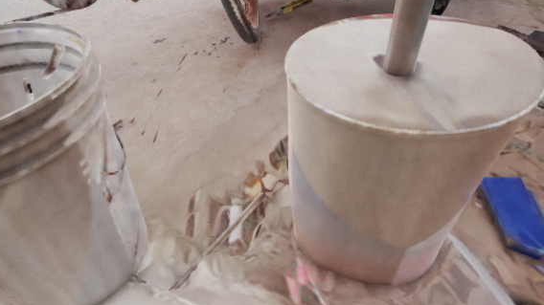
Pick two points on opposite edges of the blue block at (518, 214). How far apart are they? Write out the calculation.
Physical size ≈ 7.8 cm
Edge pixels: (496, 226), (535, 207)
Size in pixels = √((535 - 496)² + (226 - 207)²) = 43 px
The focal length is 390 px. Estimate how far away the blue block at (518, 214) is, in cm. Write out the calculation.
Depth = focal length · physical size / size in pixels = 390 · 7.8 / 43 = 70.7 cm
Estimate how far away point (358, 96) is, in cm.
40.4
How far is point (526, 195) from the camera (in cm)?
69.9
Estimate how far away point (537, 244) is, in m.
0.622
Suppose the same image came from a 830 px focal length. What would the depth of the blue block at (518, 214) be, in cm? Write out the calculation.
Depth = focal length · physical size / size in pixels = 830 · 7.8 / 43 = 150.6 cm
